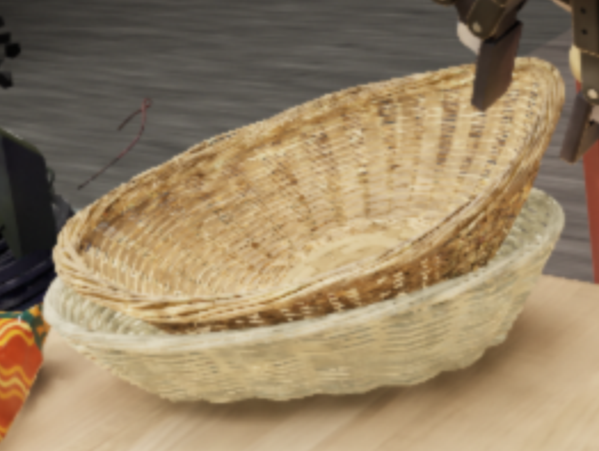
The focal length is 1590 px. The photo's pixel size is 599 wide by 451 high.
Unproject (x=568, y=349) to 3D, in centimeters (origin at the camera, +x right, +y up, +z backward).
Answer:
(11.8, -5.5, -69.6)

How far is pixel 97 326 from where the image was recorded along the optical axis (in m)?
0.734

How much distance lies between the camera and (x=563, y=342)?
0.703m

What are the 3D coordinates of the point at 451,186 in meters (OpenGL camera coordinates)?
(0.073, 0.018, -0.754)

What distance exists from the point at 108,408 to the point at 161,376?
0.178 ft

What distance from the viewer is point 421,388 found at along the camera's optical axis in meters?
0.690

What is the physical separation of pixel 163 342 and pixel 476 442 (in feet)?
0.435

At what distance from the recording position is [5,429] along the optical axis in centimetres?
72.3

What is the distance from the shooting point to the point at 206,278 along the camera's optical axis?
2.447 feet

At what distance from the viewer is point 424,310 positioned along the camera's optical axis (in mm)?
645

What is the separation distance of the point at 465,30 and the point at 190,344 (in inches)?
6.58

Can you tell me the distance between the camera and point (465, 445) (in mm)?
639

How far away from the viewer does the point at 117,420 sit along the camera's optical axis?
2.355ft
